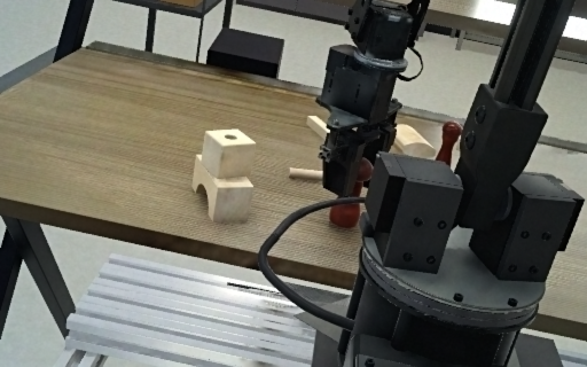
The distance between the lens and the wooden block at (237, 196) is 551 mm.
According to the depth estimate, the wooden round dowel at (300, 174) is 651 mm from the camera.
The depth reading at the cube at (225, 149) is 543 mm.
